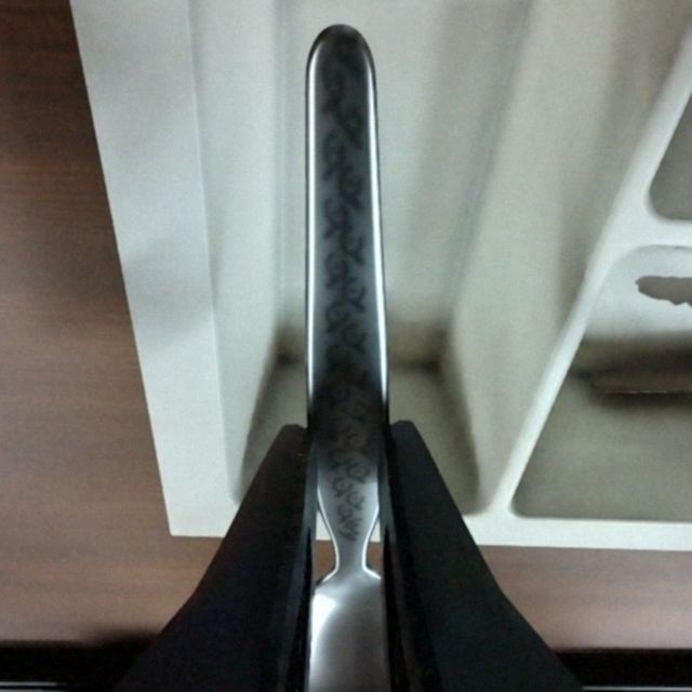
the spot at (106, 68) distance to camera: 10.0 centimeters
the spot at (28, 270) distance to camera: 18.9 centimeters
the spot at (458, 477) distance to camera: 19.4 centimeters
the spot at (290, 133) distance to camera: 15.8 centimeters
the spot at (308, 287) distance to camera: 7.4 centimeters
the spot at (157, 486) distance to camera: 26.7 centimeters
the spot at (622, 248) camera range: 12.5 centimeters
